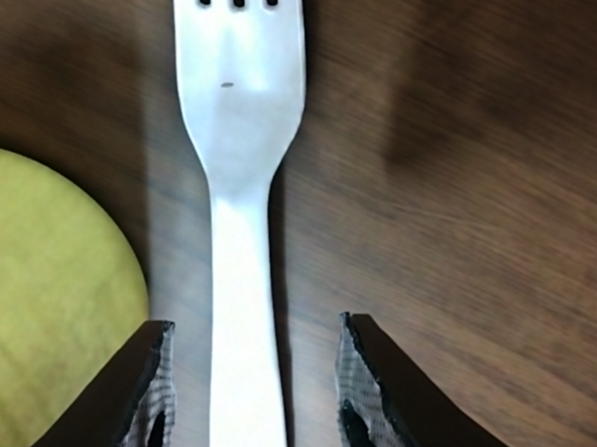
Query: How long would a straight line from pixel (120, 422) to the white fork at (231, 124) be? Roughly is fine. Don't use digits.
Result: Six centimetres
Query: dist pixel (197, 387) to pixel (76, 376)? Roughly is fine. Don't use digits.
Result: Five centimetres
Query: Which is closer to where the photo was taken from, pixel (120, 422) or the white fork at (231, 124)?
Result: Pixel (120, 422)
Query: Pixel (421, 104) vs pixel (197, 387): is the first one nearer the camera?
Result: Yes
